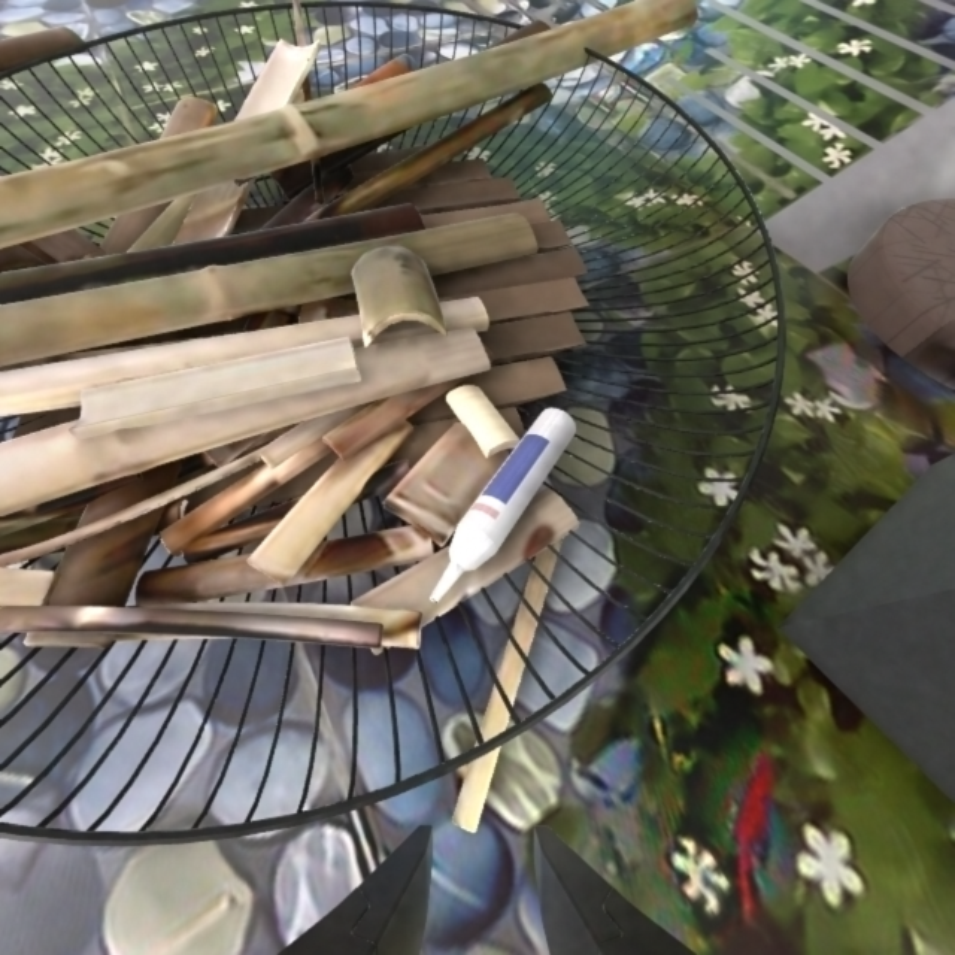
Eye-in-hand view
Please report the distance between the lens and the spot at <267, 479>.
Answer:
180mm
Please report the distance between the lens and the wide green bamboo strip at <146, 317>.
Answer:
197mm
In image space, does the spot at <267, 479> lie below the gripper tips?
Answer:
no
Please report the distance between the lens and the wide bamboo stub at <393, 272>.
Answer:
200mm
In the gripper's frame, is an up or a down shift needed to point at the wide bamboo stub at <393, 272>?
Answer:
up
